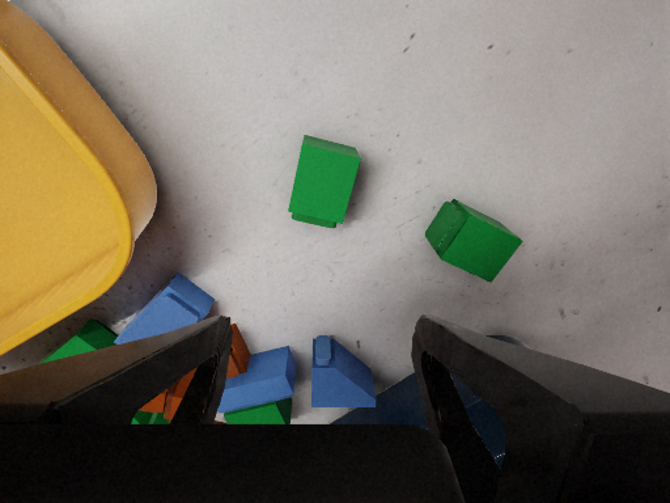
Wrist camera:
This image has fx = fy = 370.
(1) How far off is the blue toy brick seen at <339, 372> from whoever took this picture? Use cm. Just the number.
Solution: 25.6
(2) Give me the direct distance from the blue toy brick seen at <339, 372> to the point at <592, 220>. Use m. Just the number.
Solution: 0.201
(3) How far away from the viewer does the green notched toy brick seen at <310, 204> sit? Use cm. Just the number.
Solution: 20.3
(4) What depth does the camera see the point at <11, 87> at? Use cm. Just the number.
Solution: 19.8
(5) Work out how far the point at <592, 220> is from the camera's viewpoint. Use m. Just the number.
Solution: 0.248
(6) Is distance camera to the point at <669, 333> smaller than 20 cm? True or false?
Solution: false
